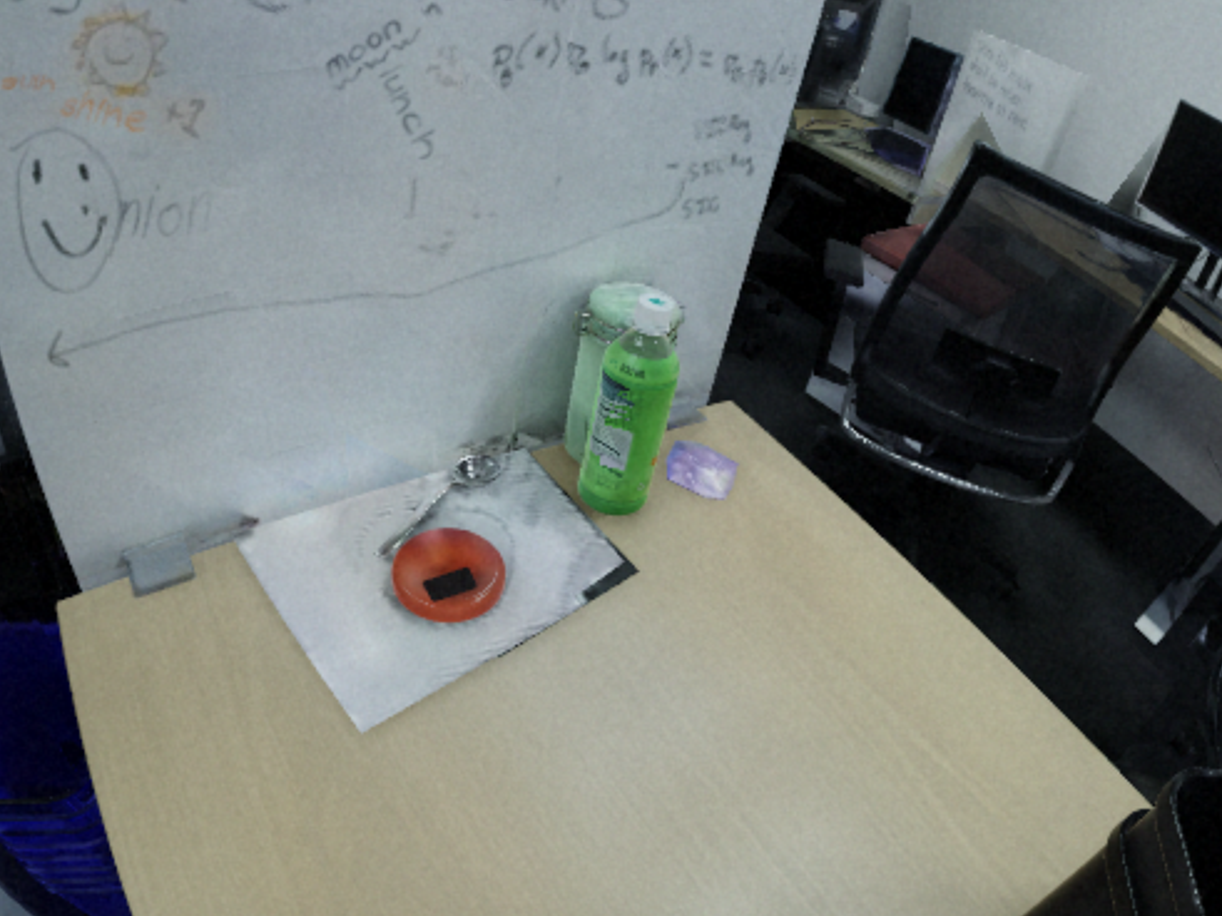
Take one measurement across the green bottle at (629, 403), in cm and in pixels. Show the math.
True size ≈ 6.4 cm
Endpoints: (595, 395), (668, 413)
Apparent size = √((668 − 595)² + (413 − 395)²) = 75 px
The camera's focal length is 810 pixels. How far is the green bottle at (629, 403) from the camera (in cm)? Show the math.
Distance from the camera = focal length × true size ÷ apparent size = 810 × 6.4 ÷ 75 = 69.1 cm
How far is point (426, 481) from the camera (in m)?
0.719
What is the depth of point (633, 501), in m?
0.733
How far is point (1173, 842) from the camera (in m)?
0.347
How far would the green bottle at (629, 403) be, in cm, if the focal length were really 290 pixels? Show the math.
Distance from the camera = focal length × true size ÷ apparent size = 290 × 6.4 ÷ 75 = 24.7 cm
